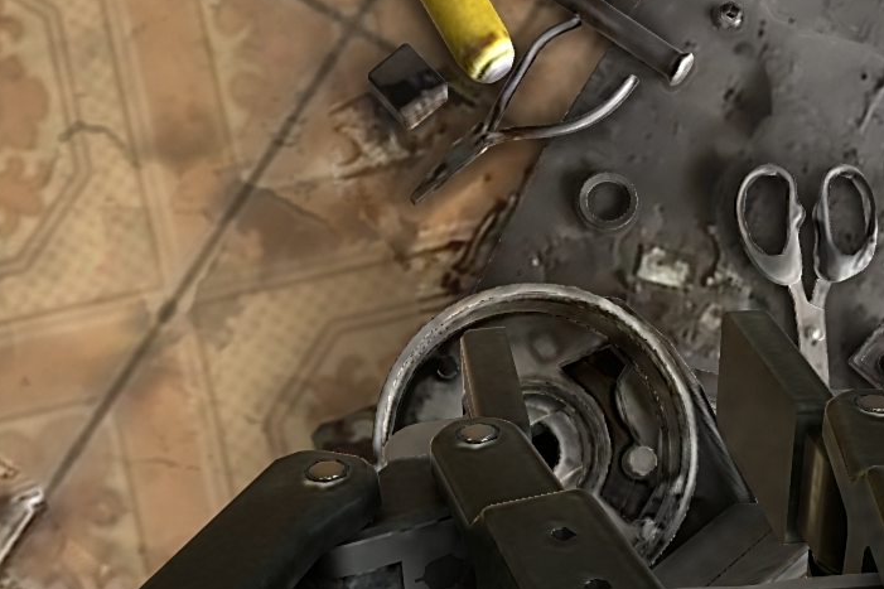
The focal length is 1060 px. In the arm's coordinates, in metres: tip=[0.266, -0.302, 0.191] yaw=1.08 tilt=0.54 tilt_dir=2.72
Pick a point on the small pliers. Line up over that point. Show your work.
Small pliers: pixel (448, 170)
Going straight down, the gripper lands at: (552, 431)
Error right in the image ≈ -0.026 m
Error up in the image ≈ 0.130 m
Image right, in the arm's axes = (cos(yaw), sin(yaw)) = (cos(1.08), sin(1.08)) = (0.471, 0.882)
Image up, in the arm's axes = (-sin(yaw), cos(yaw)) = (-0.882, 0.471)
Move = error right × image right + error up × image up = -0.026 × (0.471, 0.882) + 0.130 × (-0.882, 0.471) = (-0.127, 0.038) m
New position = tip + move = (0.266, -0.302) + (-0.127, 0.038) = (0.139, -0.264) m
Length of the move = √((-0.127)² + 0.038²) = 0.133 m
Lined up before the move (within 0.02 m)? 0.133 ≥ 0.02, so no
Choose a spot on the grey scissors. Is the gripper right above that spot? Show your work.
Grey scissors: pixel (834, 262)
Going straight down, the gripper lands at: (552, 431)
Error right in the image ≈ 0.140 m
Error up in the image ≈ 0.074 m
Image right, in the arm's axes = (cos(yaw), sin(yaw)) = (cos(1.08), sin(1.08)) = (0.471, 0.882)
Image up, in the arm's axes = (-sin(yaw), cos(yaw)) = (-0.882, 0.471)
Move = error right × image right + error up × image up = 0.140 × (0.471, 0.882) + 0.074 × (-0.882, 0.471) = (0.001, 0.158) m
New position = tip + move = (0.266, -0.302) + (0.001, 0.158) = (0.267, -0.144) m
Length of the move = √(0.001² + 0.158²) = 0.158 m
Lined up (within 0.02 m)? 0.158 ≥ 0.02, so no
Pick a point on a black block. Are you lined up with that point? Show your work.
Black block: pixel (420, 90)
Going straight down, the gripper lands at: (552, 431)
Error right in the image ≈ -0.036 m
Error up in the image ≈ 0.163 m
Image right, in the arm's axes = (cos(yaw), sin(yaw)) = (cos(1.08), sin(1.08)) = (0.471, 0.882)
Image up, in the arm's axes = (-sin(yaw), cos(yaw)) = (-0.882, 0.471)
Move = error right × image right + error up × image up = -0.036 × (0.471, 0.882) + 0.163 × (-0.882, 0.471) = (-0.161, 0.045) m
New position = tip + move = (0.266, -0.302) + (-0.161, 0.045) = (0.105, -0.257) m
Length of the move = √((-0.161)² + 0.045²) = 0.167 m
Lined up (within 0.02 m)? 0.167 ≥ 0.02, so no
